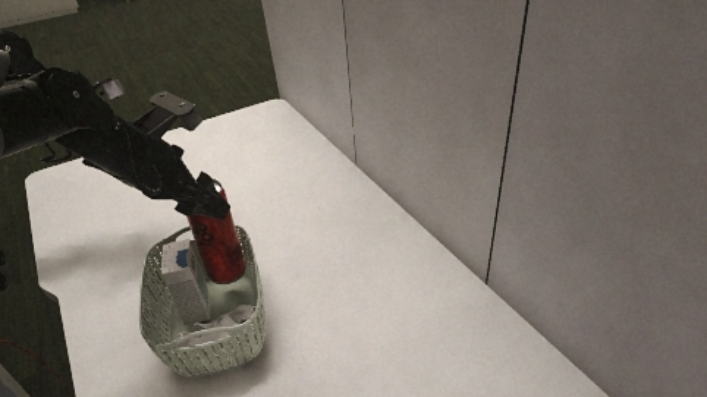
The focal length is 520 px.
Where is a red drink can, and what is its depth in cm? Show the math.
Location: (210, 246)
Edge pixels: (199, 252), (238, 239)
Size in the image = √((238 − 199)² + (252 − 239)²) = 41 px
Actual size ≈ 5.5 cm
Distance from the camera = focal length × actual size ÷ size in the image = 520 × 5.5 ÷ 41 = 69.8 cm
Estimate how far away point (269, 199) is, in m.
0.983
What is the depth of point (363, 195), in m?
0.974
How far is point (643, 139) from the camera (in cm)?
45.7
